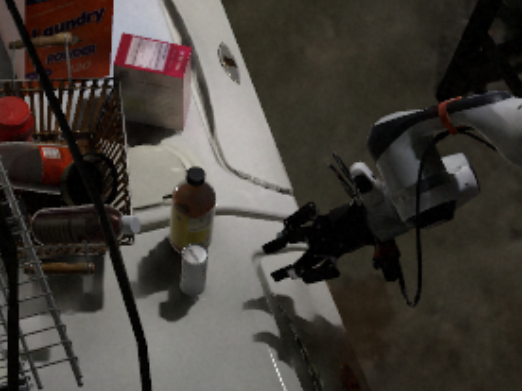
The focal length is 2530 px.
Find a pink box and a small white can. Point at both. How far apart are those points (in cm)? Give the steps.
Pink box: at (154, 93), depth ≈ 419.9 cm
Small white can: at (190, 267), depth ≈ 398.9 cm
Offset in the image plane ≈ 27.2 cm
Depth offset = 419.9 - 398.9 = 21.0 cm
Total distance = √(offset in the image plane² + depth offset²) = √(27.2² + 21.0²) = 34.4 cm
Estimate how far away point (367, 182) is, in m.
3.94
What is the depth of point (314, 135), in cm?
544.8
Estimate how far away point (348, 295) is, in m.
5.17
